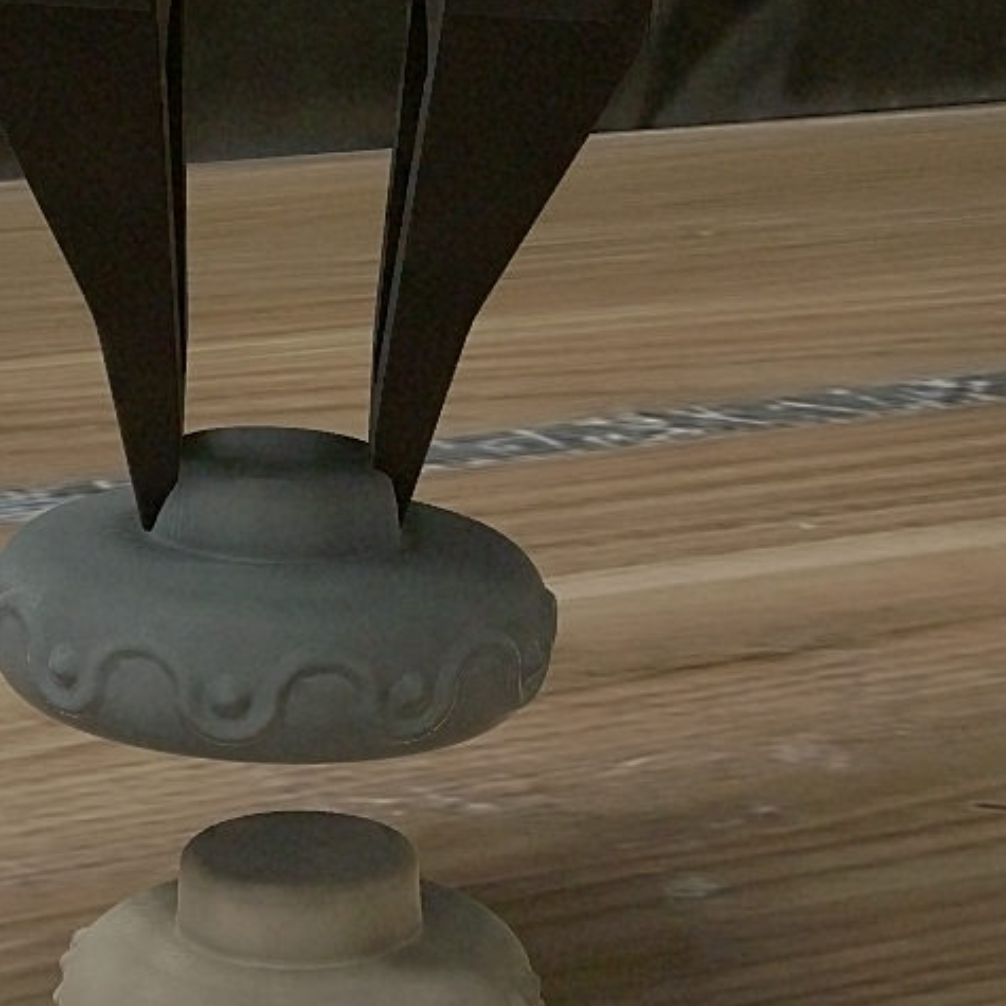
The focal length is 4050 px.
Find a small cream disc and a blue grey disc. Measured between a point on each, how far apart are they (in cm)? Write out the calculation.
Small cream disc: at (306, 932), depth ≈ 42.6 cm
Blue grey disc: at (259, 570), depth ≈ 41.5 cm
Offset in the image plane ≈ 3.8 cm
Depth offset = 42.6 - 41.5 = 1.1 cm
Total distance = √(offset in the image plane² + depth offset²) = √(3.8² + 1.1²) = 4.0 cm
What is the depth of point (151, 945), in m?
0.433
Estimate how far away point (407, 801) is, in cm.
53.0
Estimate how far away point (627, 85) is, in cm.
100.3
